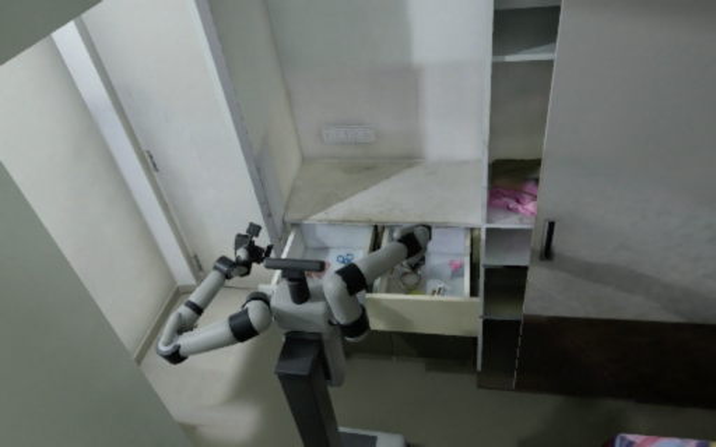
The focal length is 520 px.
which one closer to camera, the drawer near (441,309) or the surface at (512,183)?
drawer near (441,309)
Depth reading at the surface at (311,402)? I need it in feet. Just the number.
5.2
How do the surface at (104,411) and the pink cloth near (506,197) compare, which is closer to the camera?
surface at (104,411)
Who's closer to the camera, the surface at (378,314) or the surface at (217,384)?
surface at (378,314)
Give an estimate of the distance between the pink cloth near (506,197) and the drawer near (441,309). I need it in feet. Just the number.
1.9
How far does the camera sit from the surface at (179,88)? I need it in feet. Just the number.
8.5
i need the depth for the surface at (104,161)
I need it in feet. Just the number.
9.2
